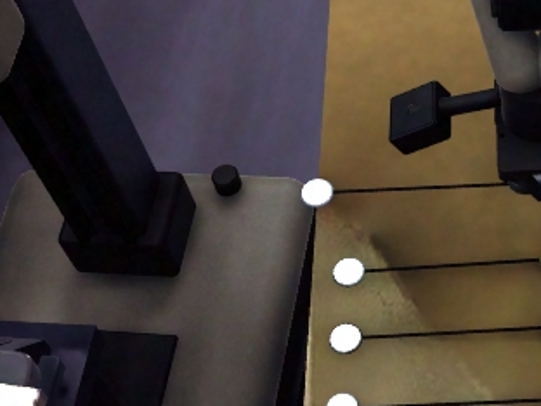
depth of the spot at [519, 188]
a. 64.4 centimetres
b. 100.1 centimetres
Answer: b.
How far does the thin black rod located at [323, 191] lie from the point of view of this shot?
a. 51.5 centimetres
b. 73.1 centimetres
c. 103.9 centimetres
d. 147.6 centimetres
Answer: c.
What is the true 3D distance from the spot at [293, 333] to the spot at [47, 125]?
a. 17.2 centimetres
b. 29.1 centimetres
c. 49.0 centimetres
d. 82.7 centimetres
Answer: c.
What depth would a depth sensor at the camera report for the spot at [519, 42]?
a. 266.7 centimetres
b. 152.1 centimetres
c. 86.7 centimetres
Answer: c.
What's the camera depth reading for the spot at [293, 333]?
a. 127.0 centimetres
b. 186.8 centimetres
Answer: b.
